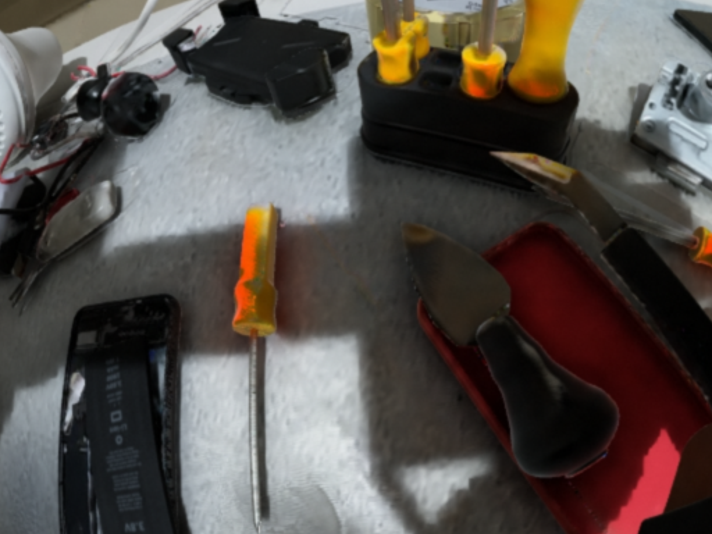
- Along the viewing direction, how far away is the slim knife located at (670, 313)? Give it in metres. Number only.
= 0.08
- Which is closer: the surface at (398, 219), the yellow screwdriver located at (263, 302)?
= yellow screwdriver located at (263, 302)
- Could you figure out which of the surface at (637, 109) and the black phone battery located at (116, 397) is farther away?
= surface at (637, 109)
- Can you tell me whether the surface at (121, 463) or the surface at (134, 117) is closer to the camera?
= surface at (121, 463)
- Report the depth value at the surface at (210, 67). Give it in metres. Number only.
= 0.23
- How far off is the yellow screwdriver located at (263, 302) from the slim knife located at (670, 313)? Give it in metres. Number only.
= 0.13
